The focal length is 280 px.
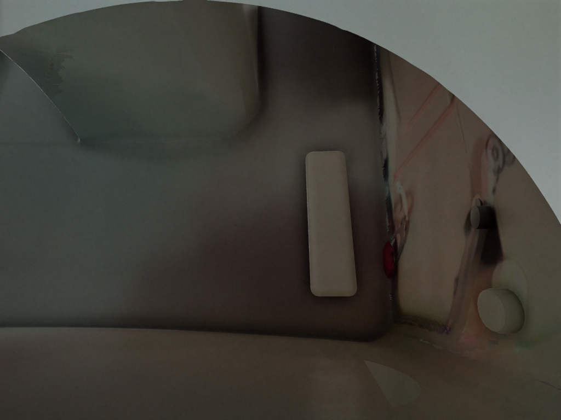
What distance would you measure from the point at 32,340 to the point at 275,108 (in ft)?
0.525

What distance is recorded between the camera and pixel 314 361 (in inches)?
3.38

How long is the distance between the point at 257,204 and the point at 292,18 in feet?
0.424

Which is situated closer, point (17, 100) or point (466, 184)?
point (466, 184)

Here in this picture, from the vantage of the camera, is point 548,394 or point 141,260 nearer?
point 548,394

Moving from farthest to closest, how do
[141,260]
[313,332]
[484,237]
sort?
[141,260] > [313,332] > [484,237]

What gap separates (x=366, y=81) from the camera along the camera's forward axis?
16.7 cm

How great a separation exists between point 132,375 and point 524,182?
102mm

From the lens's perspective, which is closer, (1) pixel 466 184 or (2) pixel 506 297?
(2) pixel 506 297

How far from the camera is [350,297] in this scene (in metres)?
0.137

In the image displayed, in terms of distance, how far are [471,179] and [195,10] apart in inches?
4.57

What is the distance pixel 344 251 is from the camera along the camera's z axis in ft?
0.442

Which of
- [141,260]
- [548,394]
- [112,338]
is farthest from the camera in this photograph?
[141,260]

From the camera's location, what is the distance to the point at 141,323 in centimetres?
15.1

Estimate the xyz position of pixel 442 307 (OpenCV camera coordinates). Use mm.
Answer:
(58, 35, 99)

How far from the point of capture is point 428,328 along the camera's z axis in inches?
4.12

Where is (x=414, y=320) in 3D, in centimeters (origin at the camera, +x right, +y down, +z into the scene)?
(5.6, 4.6, 11.5)

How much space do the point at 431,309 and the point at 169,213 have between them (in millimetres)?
142

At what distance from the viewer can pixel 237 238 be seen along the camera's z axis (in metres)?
0.154

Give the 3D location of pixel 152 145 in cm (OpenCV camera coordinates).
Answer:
(-8.2, -4.1, 17.7)

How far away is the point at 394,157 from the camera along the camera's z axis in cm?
14.1

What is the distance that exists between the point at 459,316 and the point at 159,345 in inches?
4.09

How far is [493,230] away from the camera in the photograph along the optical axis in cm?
7.5
